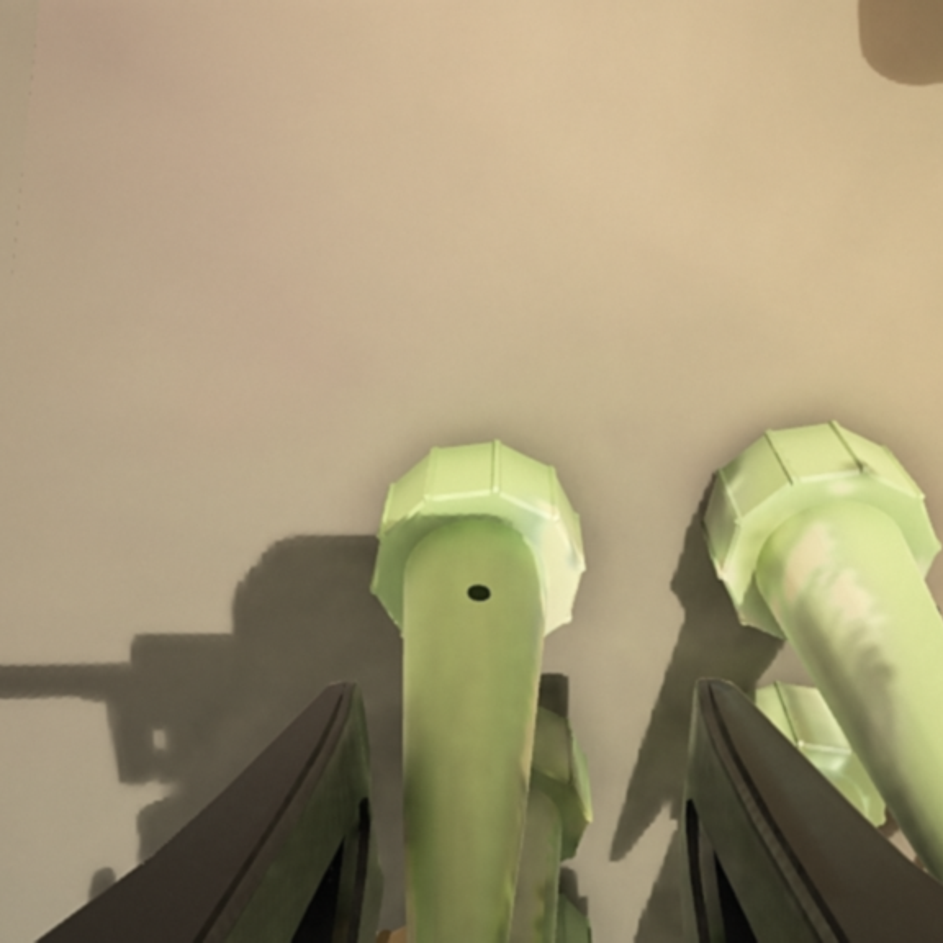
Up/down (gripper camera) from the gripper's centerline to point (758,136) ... Up.
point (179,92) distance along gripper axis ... 5.4 cm.
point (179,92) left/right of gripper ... Left.
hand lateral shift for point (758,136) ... 3.1 cm right.
